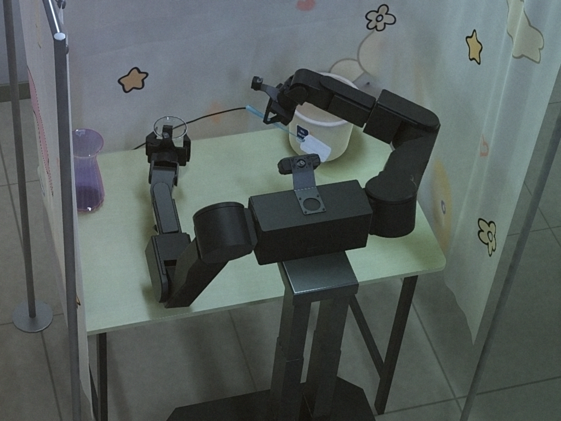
**Question:** Order the point at (411, 187) and the point at (49, 257) by distance to the camera: which is closest?
**Answer:** the point at (411, 187)

**Question:** Figure out whether the sponge cup brush at pixel (312, 142) or the point at (28, 129) is nearer the camera.
**Answer:** the sponge cup brush at pixel (312, 142)

**Question:** Depth to the point at (425, 359), please. In feet, please. A rough figure will do.
**Answer:** 14 ft

**Question:** What distance separates the point at (188, 248) from the camera? In feet, please. A rough figure will do.
**Answer:** 10 ft

**Question:** Camera-to-point at (303, 96) range? In feet, please. A rough figure will do.
**Answer:** 11 ft

